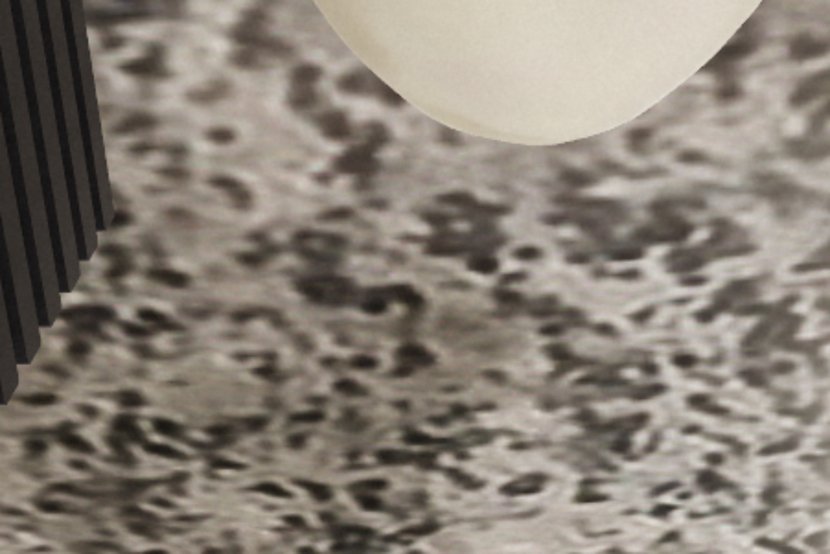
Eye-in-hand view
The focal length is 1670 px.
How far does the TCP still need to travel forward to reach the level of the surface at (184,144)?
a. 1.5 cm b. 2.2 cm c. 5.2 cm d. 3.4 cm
c
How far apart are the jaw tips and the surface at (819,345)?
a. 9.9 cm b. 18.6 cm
a
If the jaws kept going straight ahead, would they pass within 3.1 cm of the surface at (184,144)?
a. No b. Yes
a
